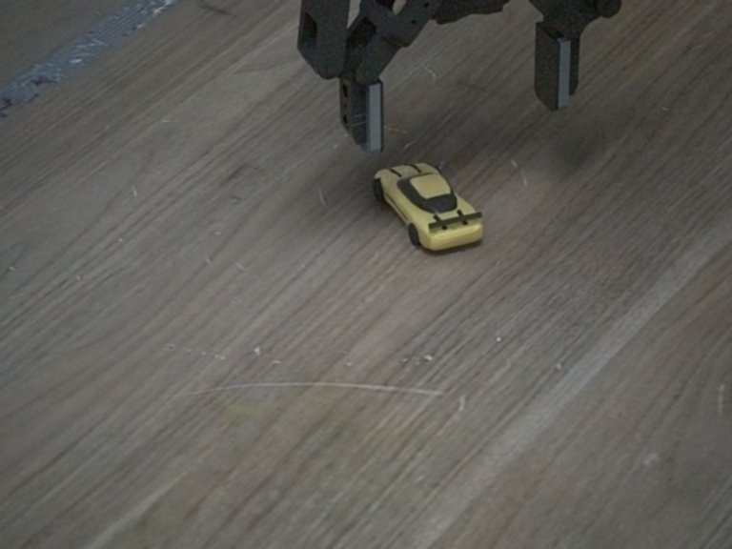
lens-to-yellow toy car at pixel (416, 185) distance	4.0 feet
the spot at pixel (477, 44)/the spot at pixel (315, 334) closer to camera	the spot at pixel (315, 334)
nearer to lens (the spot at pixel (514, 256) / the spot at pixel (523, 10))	the spot at pixel (514, 256)
